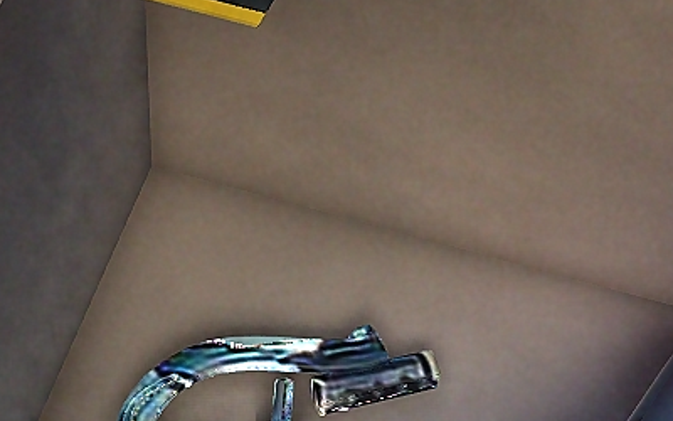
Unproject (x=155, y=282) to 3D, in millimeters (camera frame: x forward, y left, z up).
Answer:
(441, 72, -29)

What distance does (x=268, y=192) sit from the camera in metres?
0.469

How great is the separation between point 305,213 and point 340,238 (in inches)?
0.75

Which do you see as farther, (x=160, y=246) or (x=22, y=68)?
(x=160, y=246)

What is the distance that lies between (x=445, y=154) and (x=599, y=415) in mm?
117

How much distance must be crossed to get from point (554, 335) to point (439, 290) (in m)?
0.049

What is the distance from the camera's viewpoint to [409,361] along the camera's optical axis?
41.8cm

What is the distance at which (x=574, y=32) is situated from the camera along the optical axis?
1.175 ft

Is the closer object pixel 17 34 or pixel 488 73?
pixel 17 34

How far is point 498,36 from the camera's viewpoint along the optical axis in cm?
36.7

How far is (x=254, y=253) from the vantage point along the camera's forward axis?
45.4 centimetres

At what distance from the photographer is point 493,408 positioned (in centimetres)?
42.6

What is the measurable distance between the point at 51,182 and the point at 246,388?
4.73 inches

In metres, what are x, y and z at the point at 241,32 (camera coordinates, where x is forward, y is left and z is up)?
(0.396, 0.034, 0.064)

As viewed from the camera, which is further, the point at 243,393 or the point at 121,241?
the point at 121,241

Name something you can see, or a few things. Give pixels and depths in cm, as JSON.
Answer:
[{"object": "dark curved clamp", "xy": [364, 371], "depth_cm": 41.4}]

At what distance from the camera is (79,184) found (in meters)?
0.375

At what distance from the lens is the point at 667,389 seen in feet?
1.263
